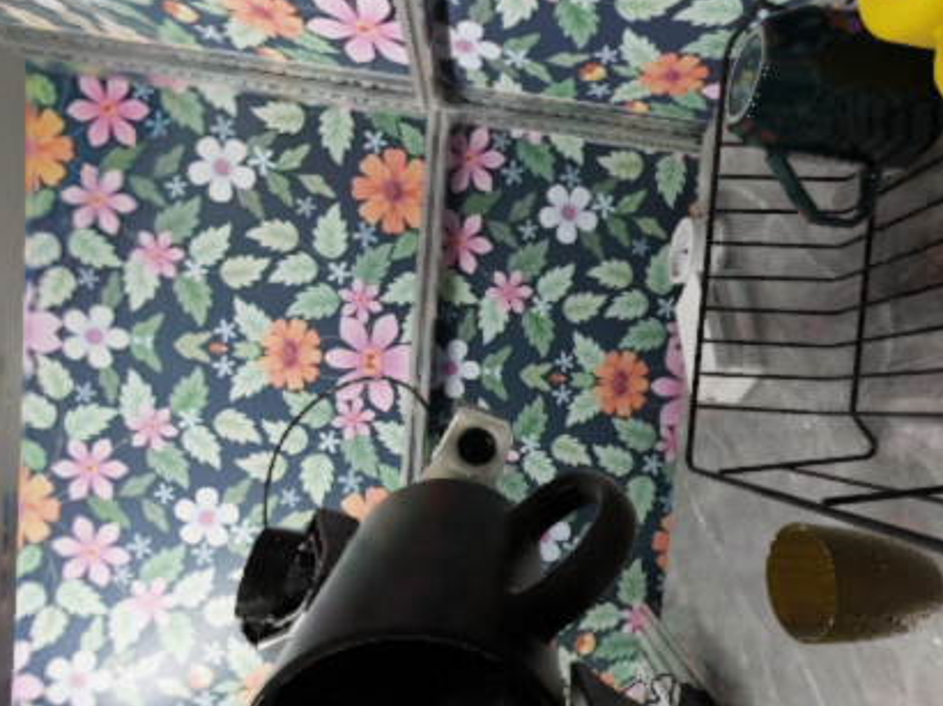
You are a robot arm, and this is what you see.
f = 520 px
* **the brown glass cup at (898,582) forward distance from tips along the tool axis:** 125 millimetres.
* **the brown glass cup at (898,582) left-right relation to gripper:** Right.
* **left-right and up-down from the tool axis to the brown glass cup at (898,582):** 204 millimetres right and 18 millimetres down.
